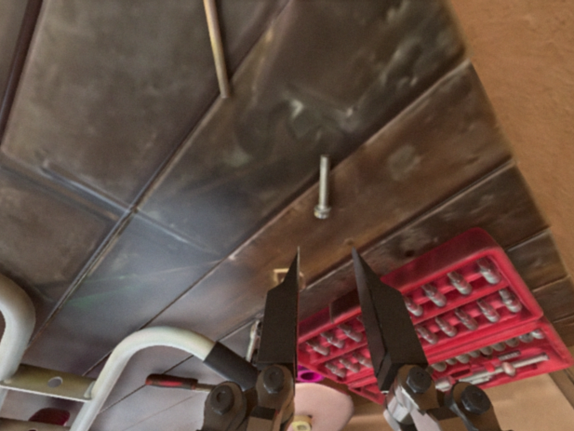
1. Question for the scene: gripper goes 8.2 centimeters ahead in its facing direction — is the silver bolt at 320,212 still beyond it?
No.
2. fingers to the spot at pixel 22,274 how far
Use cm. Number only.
29.6
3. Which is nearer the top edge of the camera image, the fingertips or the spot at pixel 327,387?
The fingertips.
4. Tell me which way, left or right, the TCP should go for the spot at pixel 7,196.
left
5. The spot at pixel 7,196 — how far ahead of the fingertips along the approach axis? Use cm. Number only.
6.2
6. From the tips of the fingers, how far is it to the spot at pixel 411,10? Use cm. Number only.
12.0
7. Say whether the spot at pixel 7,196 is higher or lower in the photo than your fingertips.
Higher.
